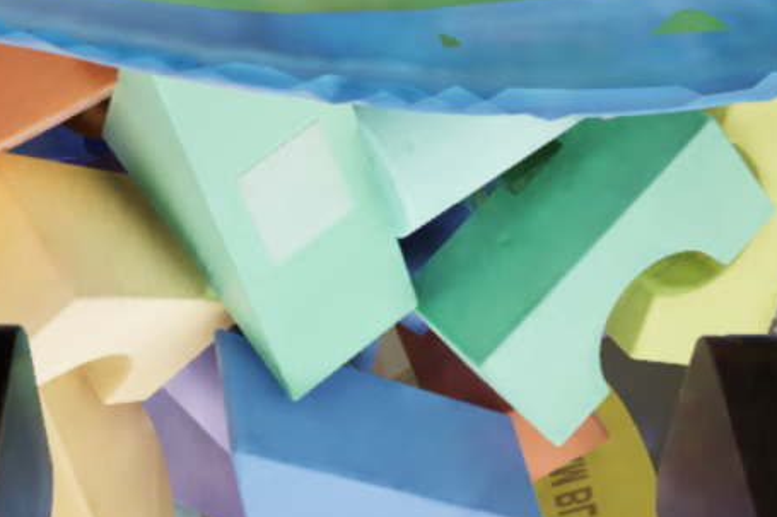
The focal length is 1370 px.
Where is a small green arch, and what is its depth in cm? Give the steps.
Pixel: (590, 229)
Edges: (476, 372), (713, 116)
Apparent size = √((713 - 476)² + (372 - 116)²) = 349 px
Physical size ≈ 7.5 cm
Depth = focal length × physical size / apparent size = 1370 × 7.5 / 349 = 29.4 cm
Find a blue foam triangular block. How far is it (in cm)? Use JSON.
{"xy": [352, 441], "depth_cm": 30.3}
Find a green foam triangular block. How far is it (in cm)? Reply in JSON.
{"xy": [309, 249], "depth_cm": 28.4}
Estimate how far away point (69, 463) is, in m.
0.301
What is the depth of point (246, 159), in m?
0.266
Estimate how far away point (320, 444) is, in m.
0.295
